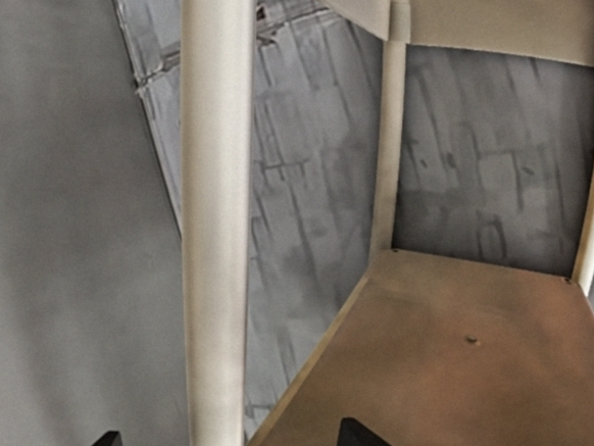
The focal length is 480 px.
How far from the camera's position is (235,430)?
117 millimetres

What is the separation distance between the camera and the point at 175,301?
40.7 centimetres

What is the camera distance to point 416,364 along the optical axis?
0.647 feet

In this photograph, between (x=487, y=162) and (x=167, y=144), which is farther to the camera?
(x=167, y=144)

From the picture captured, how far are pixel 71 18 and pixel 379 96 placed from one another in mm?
256

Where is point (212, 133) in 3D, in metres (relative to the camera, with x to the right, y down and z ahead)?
(-0.016, -0.018, 0.091)

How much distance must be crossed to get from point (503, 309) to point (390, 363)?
95 mm

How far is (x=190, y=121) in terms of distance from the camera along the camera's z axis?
0.092 meters

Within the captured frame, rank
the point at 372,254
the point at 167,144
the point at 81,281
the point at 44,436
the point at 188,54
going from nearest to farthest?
the point at 188,54 < the point at 44,436 < the point at 81,281 < the point at 372,254 < the point at 167,144

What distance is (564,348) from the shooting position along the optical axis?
0.210 meters

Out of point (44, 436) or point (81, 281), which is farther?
point (81, 281)

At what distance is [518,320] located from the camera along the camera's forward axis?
0.238 meters

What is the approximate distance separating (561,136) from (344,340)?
21.7 cm

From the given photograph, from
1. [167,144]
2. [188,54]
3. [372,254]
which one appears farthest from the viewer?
[167,144]

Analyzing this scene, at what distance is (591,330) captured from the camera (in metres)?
0.228

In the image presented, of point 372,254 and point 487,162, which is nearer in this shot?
point 487,162

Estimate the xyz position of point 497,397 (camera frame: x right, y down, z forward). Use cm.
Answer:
(8.3, 6.9, 17.4)

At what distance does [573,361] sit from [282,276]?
0.253m

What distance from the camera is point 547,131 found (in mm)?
300

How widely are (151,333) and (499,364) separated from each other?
0.908 ft

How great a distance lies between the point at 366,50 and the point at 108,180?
0.729 ft

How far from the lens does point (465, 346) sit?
0.697ft

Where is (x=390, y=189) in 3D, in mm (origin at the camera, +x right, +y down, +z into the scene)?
(66, -24, 334)
